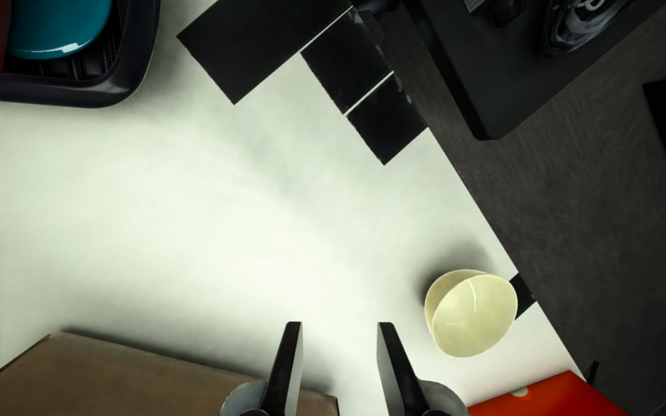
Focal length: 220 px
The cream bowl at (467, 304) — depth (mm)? The camera is 219 millimeters from the cream bowl at (467, 304).
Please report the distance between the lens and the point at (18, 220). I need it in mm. About 143 millimeters.
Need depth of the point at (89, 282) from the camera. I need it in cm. About 15.8 centimeters from the camera.
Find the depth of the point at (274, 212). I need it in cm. It's about 17.1 centimeters away.
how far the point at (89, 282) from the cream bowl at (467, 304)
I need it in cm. Somewhere around 32.5 centimeters.
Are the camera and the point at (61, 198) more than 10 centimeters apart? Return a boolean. True
